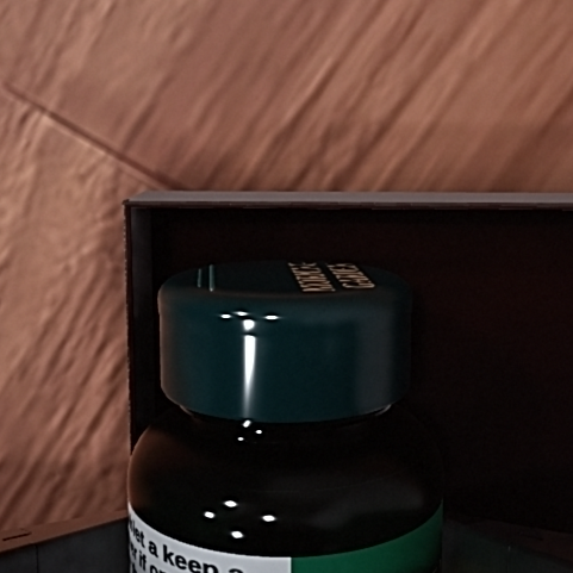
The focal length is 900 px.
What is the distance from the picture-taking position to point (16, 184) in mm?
180

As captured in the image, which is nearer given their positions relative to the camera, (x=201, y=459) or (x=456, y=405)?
(x=201, y=459)

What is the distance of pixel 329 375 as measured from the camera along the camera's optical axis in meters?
0.121

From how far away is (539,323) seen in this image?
0.165 metres

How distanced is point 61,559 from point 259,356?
3.8cm

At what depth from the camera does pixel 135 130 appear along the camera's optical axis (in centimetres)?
17.8

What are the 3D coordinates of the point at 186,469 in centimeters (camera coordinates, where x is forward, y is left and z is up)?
(12.5, 1.4, -2.5)

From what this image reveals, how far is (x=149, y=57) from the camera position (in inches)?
6.91

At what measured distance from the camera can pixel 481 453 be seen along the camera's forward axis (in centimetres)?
17.0

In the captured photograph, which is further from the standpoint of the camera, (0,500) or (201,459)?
(0,500)

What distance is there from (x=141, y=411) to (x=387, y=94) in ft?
0.255

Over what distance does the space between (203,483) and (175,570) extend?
0.043 feet

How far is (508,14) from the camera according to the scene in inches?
6.83

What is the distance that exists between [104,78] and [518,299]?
91 millimetres

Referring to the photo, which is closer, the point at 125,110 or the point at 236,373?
the point at 236,373

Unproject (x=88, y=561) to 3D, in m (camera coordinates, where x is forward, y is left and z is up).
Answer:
(0.133, 0.029, -0.040)

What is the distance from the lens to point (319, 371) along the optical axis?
121 millimetres
